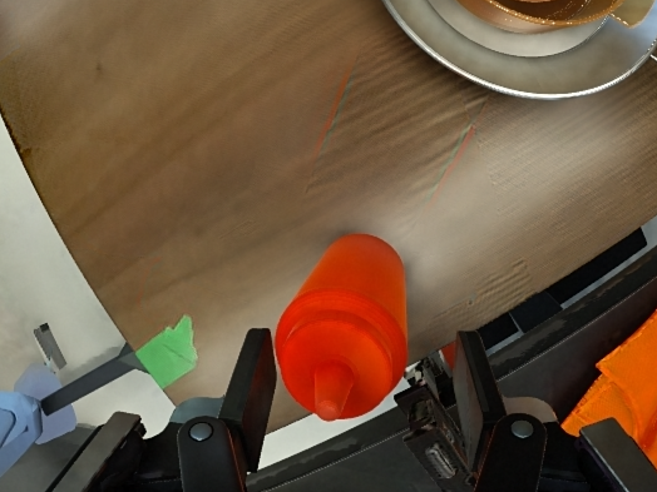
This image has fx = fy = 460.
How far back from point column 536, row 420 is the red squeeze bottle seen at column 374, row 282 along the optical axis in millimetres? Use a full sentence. Measured from the camera, the red squeeze bottle seen at column 374, row 282 sits behind point column 536, row 420 by 46 millimeters.
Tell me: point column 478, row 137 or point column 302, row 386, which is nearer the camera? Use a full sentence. Point column 478, row 137 and point column 302, row 386 differ in depth, and the closer of them is point column 302, row 386.
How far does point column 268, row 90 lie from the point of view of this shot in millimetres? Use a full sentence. By my estimate, point column 268, row 90 is 188 millimeters from the camera.
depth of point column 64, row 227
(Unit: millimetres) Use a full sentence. The distance between the camera and point column 64, row 227 comes out to 215 millimeters.
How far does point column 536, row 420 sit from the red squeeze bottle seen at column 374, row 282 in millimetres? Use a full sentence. A straight line from the red squeeze bottle seen at column 374, row 282 to point column 536, row 420 would be 62 millimeters long.
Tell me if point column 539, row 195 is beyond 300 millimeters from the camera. no
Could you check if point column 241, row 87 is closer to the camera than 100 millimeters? no
